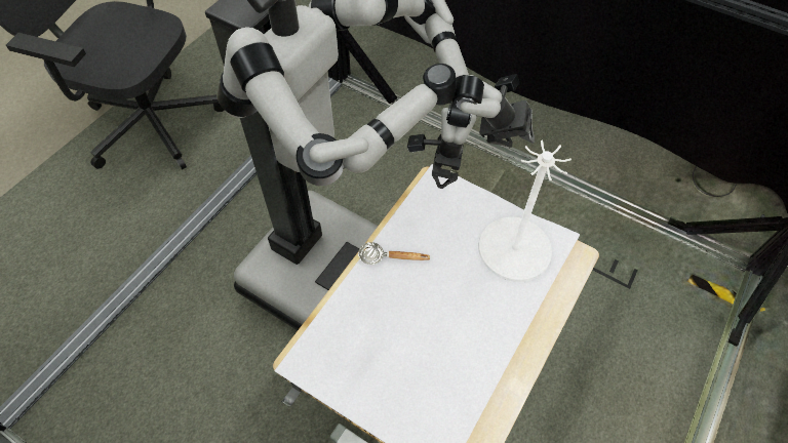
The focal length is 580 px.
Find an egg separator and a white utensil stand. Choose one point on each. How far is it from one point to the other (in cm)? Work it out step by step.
Egg separator: pixel (370, 251), depth ≈ 168.7 cm
White utensil stand: pixel (508, 241), depth ≈ 170.4 cm
Difference in the image plane ≈ 40.2 cm
Depth difference = 170.4 - 168.7 = 1.7 cm
Distance = √(difference in the image plane² + depth difference²) = √(40.2² + 1.7²) = 40.2 cm
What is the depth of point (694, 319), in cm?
223.9
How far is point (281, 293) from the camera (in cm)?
205.7
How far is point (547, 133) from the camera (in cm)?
274.1
